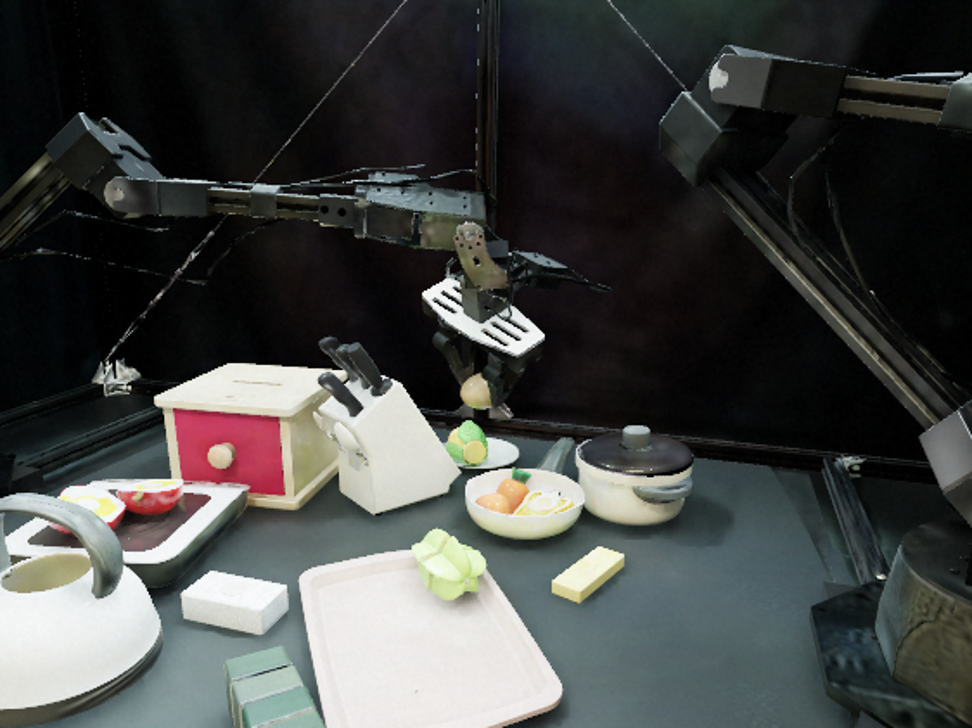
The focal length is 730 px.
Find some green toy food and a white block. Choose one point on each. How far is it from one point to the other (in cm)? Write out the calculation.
Green toy food: pixel (462, 564), depth: about 57.1 cm
White block: pixel (265, 609), depth: about 54.0 cm
Offset in the image plane: about 14.6 cm
Depth offset = 57.1 - 54.0 = 3.1 cm
Straight-line distance = sqrt(offset in the image plane^2 + depth offset^2) = sqrt(14.6^2 + 3.1^2) = 14.9 cm
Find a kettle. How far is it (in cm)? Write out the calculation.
Position in the image: (21, 628)
Opposite edges: (1, 499), (73, 715)
Span in the image = sqrt((73 - 1)^2 + (715 - 499)^2) = 228 px
True span: about 14.4 cm
Distance = focal length * true span / span in the image = 730 * 14.4 / 228 = 46.1 cm
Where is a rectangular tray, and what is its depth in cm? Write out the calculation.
Position in the image: (469, 675)
Opposite edges: (313, 668), (525, 626)
Span in the image = sqrt((525 - 313)^2 + (668 - 626)^2) = 216 px
True span: about 15.1 cm
Distance = focal length * true span / span in the image = 730 * 15.1 / 216 = 51.0 cm
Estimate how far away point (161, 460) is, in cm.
86.3
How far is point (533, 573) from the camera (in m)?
0.633
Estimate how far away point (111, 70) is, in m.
1.009
